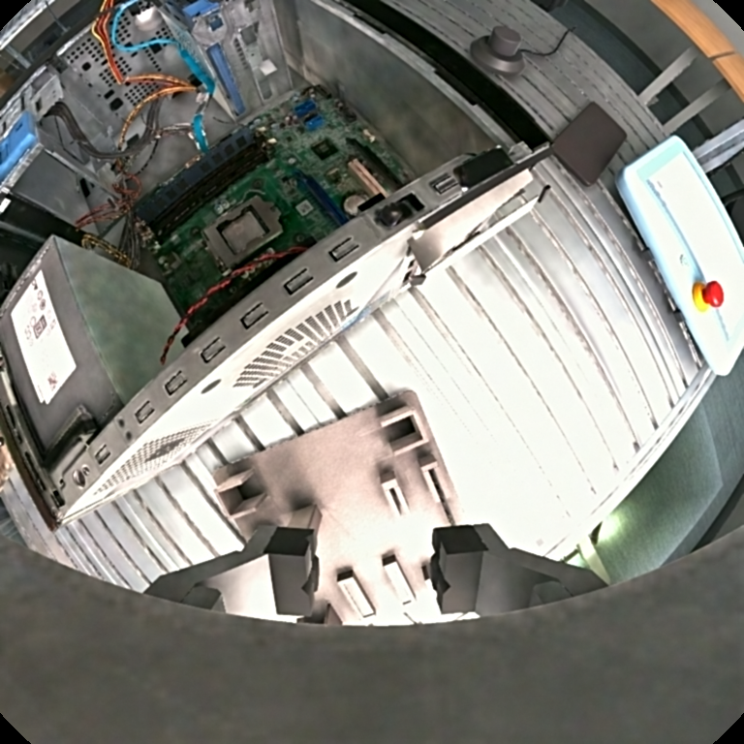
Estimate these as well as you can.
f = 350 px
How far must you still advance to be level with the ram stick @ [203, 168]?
183 mm
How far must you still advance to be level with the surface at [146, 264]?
210 mm
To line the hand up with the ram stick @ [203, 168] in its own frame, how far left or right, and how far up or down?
159 mm left / 239 mm up
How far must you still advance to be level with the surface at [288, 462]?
216 mm
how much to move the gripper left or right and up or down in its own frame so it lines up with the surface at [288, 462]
74 mm left / 36 mm down
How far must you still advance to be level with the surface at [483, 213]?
75 mm
